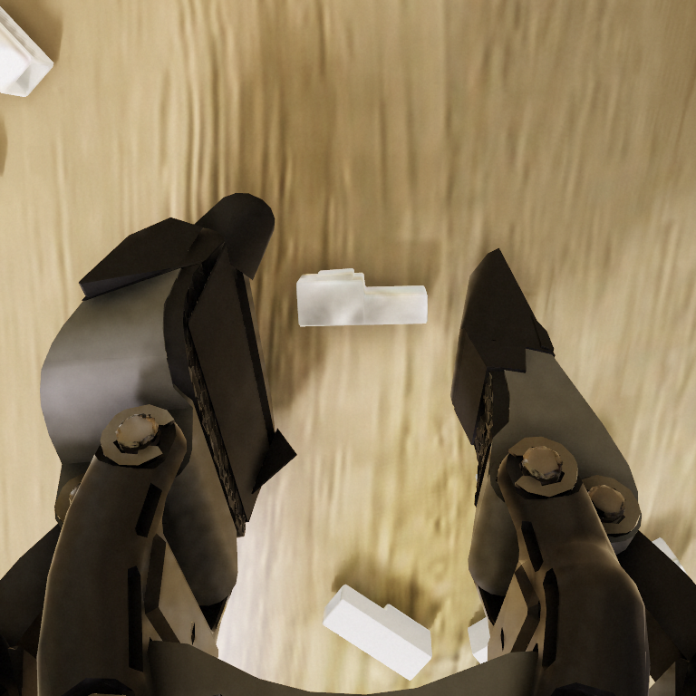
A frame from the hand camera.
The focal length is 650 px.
The depth at the spot at (582, 497) is 3 inches.
Along the optical axis, the white plastic connector seen at (408, 640) lies beyond the spot at (509, 357) by 2 inches.
From the spot at (582, 497) to the white plastic connector seen at (408, 640) it is 4 inches.
From where the picture was taken, the spot at (523, 646) is about 3 inches away.
The depth at the spot at (141, 603) is 3 inches.
The distance of the spot at (523, 646) from the spot at (509, 357) is about 2 inches.
